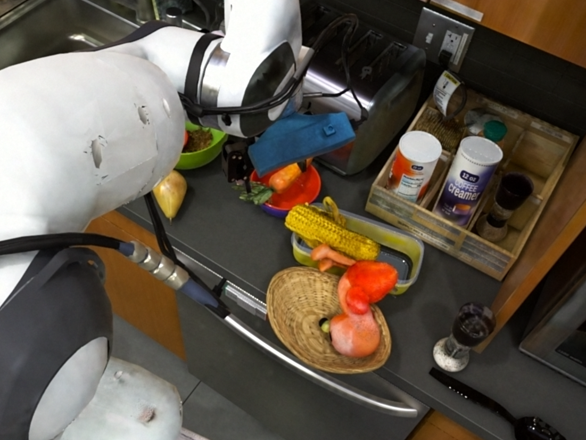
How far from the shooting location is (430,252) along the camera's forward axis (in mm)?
1182

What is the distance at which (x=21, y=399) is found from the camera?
0.285 m

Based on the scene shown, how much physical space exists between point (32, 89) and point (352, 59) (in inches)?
39.06

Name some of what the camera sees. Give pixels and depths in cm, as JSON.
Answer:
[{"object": "black ladle", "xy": [530, 431], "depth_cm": 98.4}]

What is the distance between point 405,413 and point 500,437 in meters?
0.166

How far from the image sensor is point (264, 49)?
615mm

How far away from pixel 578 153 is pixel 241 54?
80.5cm

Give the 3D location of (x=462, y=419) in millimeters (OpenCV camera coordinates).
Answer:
(284, 335, 1003)

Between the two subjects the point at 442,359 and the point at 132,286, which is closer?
the point at 442,359

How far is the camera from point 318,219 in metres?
1.045

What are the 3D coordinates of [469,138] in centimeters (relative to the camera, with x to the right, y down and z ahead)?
(32.4, -15.0, 111.1)

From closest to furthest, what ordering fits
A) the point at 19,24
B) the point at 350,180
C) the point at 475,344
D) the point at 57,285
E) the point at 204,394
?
the point at 57,285 → the point at 475,344 → the point at 350,180 → the point at 19,24 → the point at 204,394

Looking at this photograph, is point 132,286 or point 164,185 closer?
point 164,185

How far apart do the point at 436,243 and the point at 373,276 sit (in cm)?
24.0

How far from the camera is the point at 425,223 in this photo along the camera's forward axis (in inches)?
45.45

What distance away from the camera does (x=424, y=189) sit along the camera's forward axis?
45.16 inches

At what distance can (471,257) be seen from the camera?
1.150m

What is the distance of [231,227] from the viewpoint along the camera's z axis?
1.181 m
